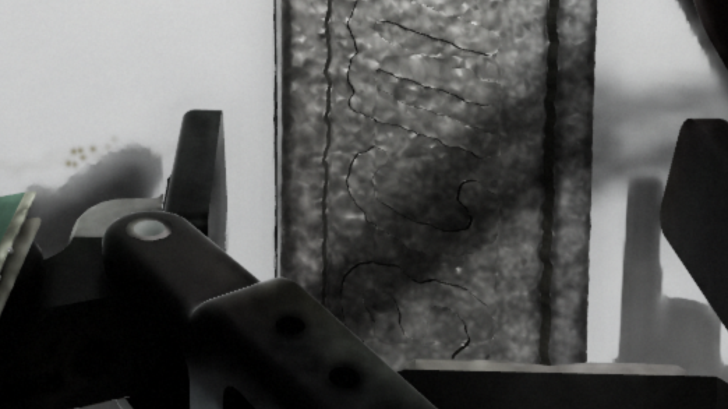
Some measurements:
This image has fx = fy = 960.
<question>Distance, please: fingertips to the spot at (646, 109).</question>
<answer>About 4.3 cm.</answer>
